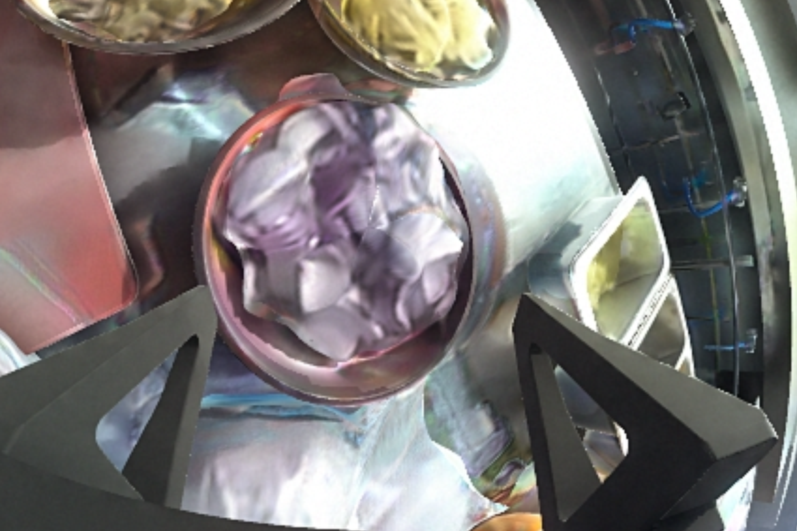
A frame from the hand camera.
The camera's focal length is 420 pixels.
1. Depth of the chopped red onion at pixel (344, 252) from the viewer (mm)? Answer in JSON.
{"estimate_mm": 223}
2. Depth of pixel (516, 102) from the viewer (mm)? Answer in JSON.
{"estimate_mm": 357}
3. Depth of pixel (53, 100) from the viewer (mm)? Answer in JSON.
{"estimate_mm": 162}
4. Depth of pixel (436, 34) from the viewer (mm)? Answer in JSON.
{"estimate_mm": 242}
